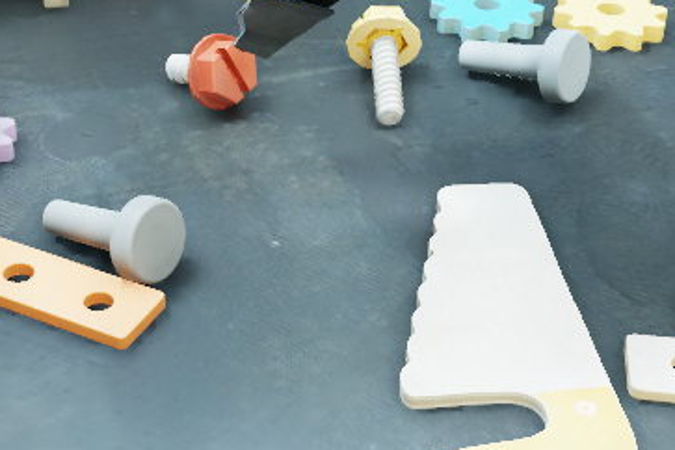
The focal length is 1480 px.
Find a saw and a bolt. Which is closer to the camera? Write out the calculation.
Saw: at (512, 343), depth ≈ 52.1 cm
Bolt: at (209, 77), depth ≈ 64.6 cm
Depths: 52.1 < 64.6
Closer: saw
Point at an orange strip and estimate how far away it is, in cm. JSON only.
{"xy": [38, 298], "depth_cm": 54.5}
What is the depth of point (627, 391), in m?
0.509
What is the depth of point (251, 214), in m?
0.598
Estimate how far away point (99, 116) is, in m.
0.662
